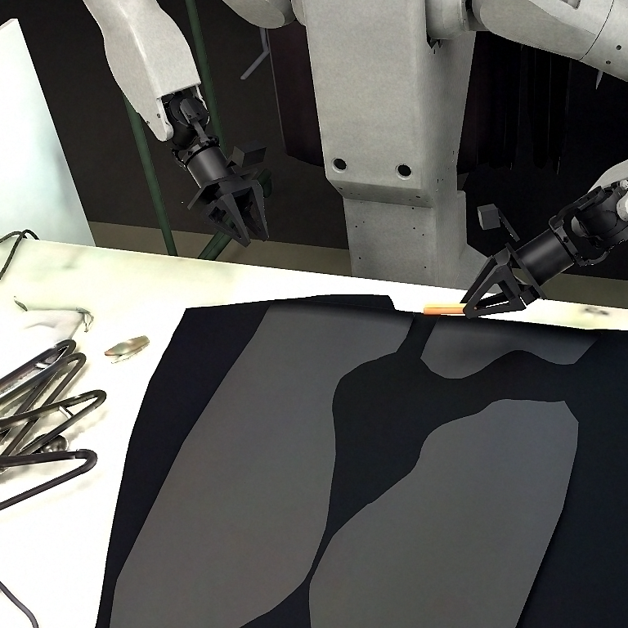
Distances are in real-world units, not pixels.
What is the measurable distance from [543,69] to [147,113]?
1199 millimetres

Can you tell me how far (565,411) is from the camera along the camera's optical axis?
1166 mm

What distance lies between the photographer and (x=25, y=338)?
148.4 cm

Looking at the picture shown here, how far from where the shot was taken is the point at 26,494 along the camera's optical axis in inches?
46.95

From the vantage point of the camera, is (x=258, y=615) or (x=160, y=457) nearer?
(x=258, y=615)

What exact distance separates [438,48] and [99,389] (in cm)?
78.9

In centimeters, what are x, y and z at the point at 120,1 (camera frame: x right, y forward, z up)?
(-27.8, 126.7, 45.0)

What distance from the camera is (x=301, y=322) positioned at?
141.2 cm

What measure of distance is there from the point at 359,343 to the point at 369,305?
4.79 inches

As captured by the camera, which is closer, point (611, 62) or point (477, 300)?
point (477, 300)

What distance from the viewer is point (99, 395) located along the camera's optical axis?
4.325ft

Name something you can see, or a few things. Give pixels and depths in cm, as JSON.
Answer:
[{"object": "black plastic hanger", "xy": [51, 456], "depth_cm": 123.3}, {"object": "black garment", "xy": [267, 448], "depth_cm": 118.4}, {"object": "small tapered clip", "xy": [129, 344], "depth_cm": 145.4}]

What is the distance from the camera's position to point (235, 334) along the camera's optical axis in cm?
142.1

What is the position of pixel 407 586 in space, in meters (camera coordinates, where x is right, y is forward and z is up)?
(0.103, 0.972, -0.301)

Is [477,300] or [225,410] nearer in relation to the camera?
[477,300]

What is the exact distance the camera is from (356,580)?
3.246 feet

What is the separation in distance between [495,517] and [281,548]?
25.4cm

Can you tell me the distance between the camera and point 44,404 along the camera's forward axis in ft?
4.412
